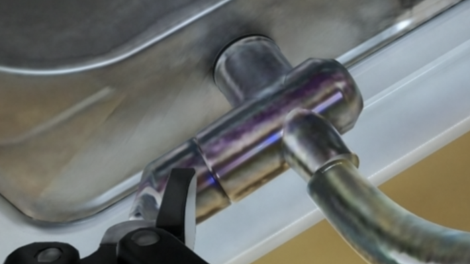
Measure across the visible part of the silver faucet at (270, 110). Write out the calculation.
Real size ≈ 9.8 cm
Opposite edges: (201, 129), (358, 87)
Apparent size = √((358 - 201)² + (129 - 87)²) = 163 px
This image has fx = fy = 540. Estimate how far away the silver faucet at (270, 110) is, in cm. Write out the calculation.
Distance = focal length × real size / apparent size = 540 × 9.8 / 163 = 32.5 cm
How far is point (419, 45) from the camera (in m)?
0.439
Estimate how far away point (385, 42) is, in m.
0.427
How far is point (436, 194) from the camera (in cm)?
40.3
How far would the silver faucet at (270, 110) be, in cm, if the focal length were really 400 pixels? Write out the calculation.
Distance = focal length × real size / apparent size = 400 × 9.8 / 163 = 24.0 cm
